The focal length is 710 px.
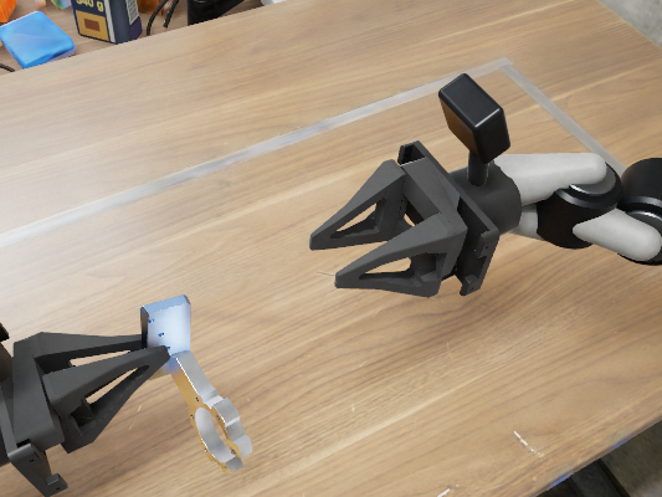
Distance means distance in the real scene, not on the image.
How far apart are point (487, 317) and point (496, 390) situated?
0.080 m

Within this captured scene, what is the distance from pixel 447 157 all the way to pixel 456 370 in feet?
0.936

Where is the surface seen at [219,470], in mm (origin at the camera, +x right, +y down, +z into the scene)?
(-93, 184, 594)

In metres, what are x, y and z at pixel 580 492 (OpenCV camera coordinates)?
(0.512, 0.501, 1.444)

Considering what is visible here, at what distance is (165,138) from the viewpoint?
2.758 feet

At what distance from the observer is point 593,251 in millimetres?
753

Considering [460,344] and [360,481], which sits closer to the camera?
[360,481]

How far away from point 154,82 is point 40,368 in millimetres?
536

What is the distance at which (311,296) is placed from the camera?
706mm

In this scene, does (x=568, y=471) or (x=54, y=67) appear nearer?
(x=568, y=471)

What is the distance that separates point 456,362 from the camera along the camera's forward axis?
2.177ft

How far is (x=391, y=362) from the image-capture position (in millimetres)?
662

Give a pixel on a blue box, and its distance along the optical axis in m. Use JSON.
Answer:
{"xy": [36, 29], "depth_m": 1.086}

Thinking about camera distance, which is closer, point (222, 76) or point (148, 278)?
point (148, 278)

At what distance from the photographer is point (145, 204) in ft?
2.543

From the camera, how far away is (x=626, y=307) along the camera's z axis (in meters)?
0.708

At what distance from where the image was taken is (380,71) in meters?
0.934

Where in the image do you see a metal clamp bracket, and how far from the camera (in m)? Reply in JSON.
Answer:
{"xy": [163, 327], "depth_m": 0.462}

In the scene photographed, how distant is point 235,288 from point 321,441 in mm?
181
